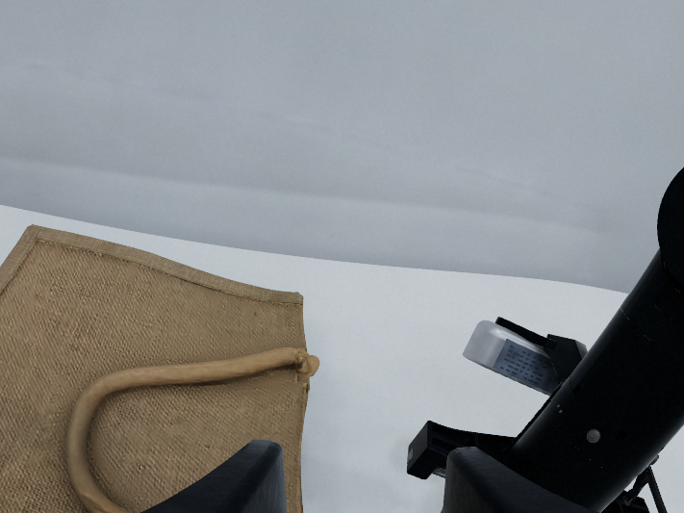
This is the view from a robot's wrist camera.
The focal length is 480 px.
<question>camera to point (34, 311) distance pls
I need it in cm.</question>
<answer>31.1 centimeters.</answer>
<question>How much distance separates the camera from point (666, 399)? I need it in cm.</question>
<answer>The camera is 14.6 centimeters from point (666, 399).</answer>
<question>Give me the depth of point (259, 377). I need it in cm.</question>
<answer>32.7 centimeters or so.</answer>
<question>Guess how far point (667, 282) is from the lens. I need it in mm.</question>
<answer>The camera is 151 millimeters from point (667, 282).</answer>
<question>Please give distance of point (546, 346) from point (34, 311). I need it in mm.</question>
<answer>I'd say 353 millimeters.</answer>
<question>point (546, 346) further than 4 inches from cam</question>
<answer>Yes.</answer>
